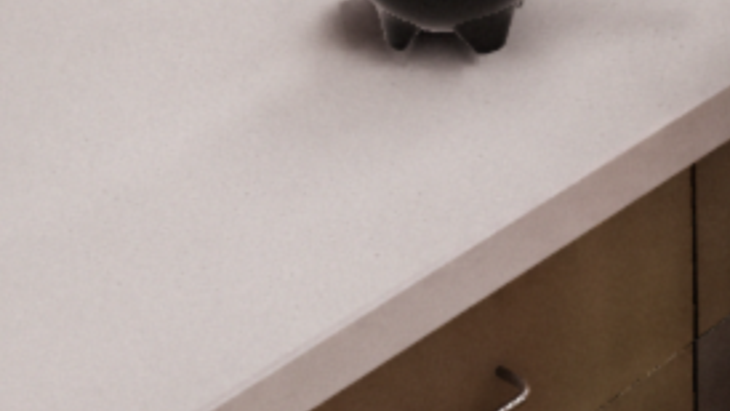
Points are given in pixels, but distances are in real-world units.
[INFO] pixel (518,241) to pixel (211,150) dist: 19.0 centimetres
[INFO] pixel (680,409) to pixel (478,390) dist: 20.8 centimetres
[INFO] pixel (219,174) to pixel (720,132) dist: 28.3 centimetres
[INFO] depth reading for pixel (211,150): 113.9 centimetres
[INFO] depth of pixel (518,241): 106.2 centimetres
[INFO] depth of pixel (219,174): 111.7 centimetres
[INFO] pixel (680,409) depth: 129.3 centimetres
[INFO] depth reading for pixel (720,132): 115.3 centimetres
